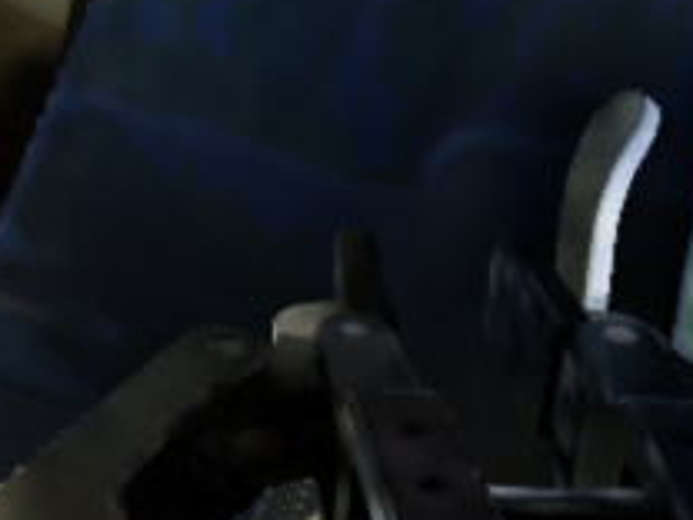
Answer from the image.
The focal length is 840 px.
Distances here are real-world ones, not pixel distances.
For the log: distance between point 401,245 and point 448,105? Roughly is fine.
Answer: 4cm
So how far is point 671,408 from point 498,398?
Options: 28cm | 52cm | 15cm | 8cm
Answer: 15cm
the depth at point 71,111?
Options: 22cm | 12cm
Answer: 22cm
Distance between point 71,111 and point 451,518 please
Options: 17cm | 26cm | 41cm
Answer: 17cm
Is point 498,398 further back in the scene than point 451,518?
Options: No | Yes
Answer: Yes
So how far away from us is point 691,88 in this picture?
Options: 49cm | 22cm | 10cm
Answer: 22cm
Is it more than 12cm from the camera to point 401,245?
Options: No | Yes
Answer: Yes
